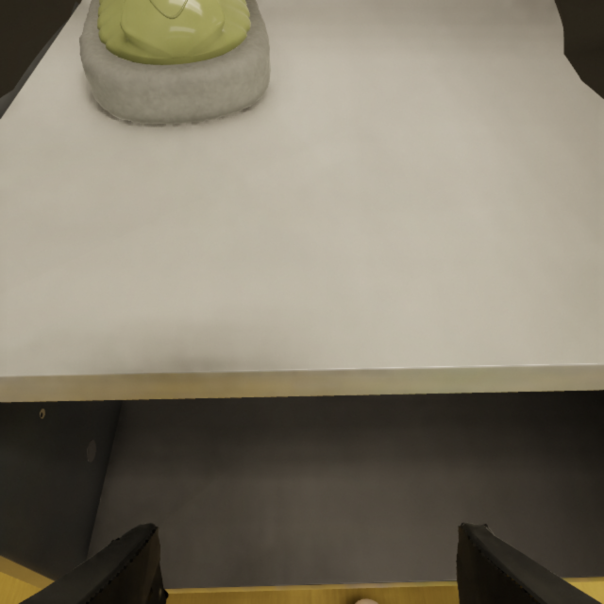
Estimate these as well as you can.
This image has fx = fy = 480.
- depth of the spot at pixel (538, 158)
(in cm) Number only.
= 18.4
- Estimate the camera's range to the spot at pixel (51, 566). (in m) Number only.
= 0.237
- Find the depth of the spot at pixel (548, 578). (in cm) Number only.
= 6.8
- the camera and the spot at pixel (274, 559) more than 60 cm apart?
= No.
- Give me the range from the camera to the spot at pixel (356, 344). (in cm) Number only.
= 13.0
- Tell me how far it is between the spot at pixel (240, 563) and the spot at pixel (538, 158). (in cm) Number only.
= 25.5
